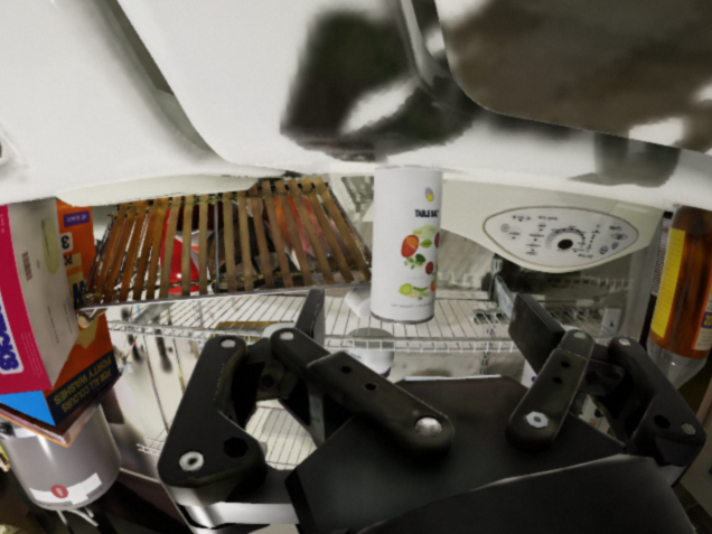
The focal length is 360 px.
What is the distance between the camera and the brown basket at (x=114, y=299)?
[A] 2041 millimeters
[B] 439 millimeters
[C] 947 millimeters
Answer:
B
What is the distance between the camera and the pink white box at (x=15, y=269)?
[A] 362 millimeters
[B] 171 millimeters
Answer:
B
What is the distance between the camera and the white salt canister at (x=409, y=273)?
[A] 303 millimeters
[B] 202 millimeters
Answer:
B
What is the distance between the camera and the spot at pixel (x=549, y=106)?
[A] 21 millimeters
[B] 99 millimeters
[C] 46 millimeters
Answer:
B
What is the distance between the camera and the spot at pixel (x=547, y=167)?
[A] 76 millimeters
[B] 220 millimeters
[C] 129 millimeters
Answer:
C
